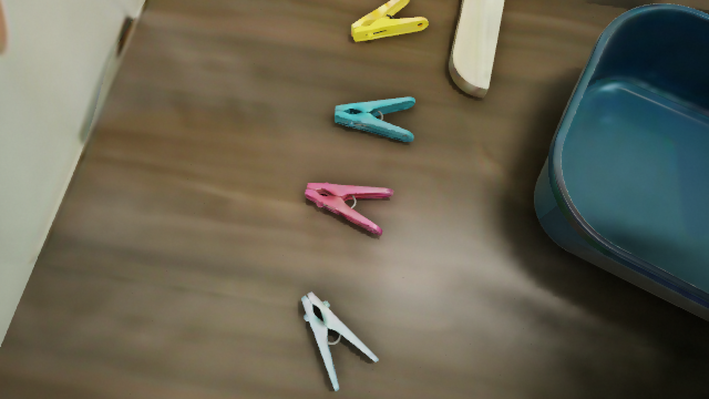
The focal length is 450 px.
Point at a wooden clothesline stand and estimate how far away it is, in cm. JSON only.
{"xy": [474, 54], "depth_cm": 31.8}
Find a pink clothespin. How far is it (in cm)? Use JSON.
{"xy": [339, 193], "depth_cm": 28.6}
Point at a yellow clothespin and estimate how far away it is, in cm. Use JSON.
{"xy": [386, 27], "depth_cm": 32.6}
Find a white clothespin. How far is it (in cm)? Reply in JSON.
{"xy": [330, 319], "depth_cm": 26.2}
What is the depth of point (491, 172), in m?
0.30
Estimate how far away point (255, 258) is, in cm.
28.5
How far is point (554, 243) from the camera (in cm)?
29.1
